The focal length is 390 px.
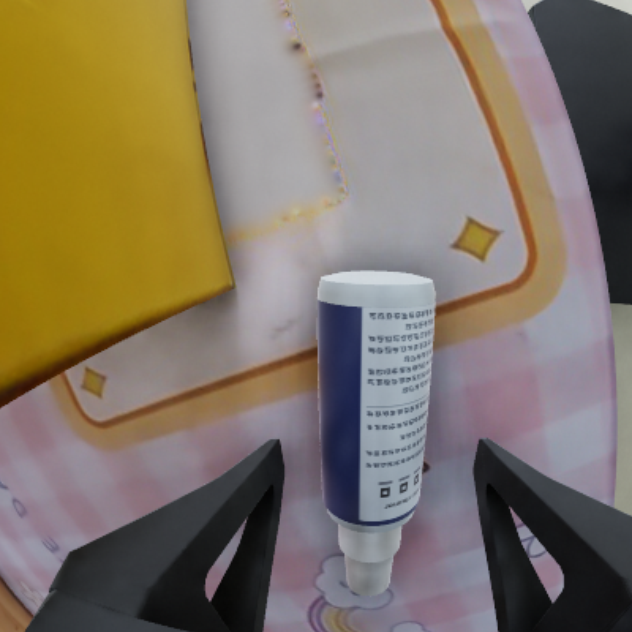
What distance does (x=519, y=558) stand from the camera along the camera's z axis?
3.13 inches

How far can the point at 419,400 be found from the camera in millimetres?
97

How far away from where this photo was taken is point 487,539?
90mm

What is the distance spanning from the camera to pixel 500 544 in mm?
84

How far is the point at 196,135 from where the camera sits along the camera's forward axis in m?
0.110

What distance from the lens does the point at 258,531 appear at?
0.096 meters

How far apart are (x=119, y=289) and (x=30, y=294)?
0.021 meters

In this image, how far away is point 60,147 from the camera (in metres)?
0.052

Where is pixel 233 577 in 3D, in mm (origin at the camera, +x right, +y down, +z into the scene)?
(-25, 69, 86)

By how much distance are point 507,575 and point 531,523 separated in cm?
2.7

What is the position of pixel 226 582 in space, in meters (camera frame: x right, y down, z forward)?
(-0.026, 0.070, 0.085)

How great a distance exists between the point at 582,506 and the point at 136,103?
12.9 centimetres

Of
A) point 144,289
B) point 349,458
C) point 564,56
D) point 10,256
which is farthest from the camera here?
point 564,56

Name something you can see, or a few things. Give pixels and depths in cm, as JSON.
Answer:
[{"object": "white blue bottle", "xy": [386, 329], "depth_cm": 8.9}]

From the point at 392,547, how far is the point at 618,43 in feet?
2.821

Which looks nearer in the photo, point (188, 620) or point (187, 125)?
point (188, 620)

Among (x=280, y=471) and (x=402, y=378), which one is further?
(x=280, y=471)

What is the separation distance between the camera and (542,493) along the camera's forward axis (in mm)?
64
